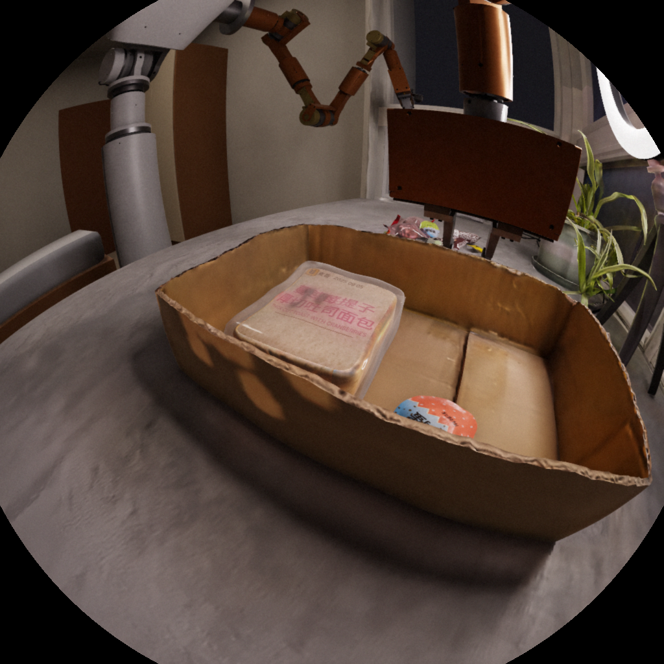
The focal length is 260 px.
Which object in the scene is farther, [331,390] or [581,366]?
[581,366]

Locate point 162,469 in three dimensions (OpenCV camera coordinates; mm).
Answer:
(-89, 72, 102)

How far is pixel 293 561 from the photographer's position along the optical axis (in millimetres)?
75

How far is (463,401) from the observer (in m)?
0.137

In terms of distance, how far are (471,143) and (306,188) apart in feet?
6.201

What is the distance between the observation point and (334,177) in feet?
5.200

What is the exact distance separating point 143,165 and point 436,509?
79.3 cm

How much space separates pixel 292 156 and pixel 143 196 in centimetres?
155.6

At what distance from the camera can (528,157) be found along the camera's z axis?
0.118m

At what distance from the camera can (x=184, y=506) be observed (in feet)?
0.290

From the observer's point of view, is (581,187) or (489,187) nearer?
(489,187)

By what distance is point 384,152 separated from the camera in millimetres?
877

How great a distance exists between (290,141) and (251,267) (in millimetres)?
1983

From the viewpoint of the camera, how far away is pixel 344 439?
8.5 cm

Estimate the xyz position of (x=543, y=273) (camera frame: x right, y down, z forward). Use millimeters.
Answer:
(399, -109, 364)

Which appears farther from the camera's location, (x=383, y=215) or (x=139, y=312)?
(x=383, y=215)

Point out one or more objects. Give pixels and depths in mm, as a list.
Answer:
- brown cardboard box (483, 314): 193 mm
- potted spider plant (567, 255): 310 mm

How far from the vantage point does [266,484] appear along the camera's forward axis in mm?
104
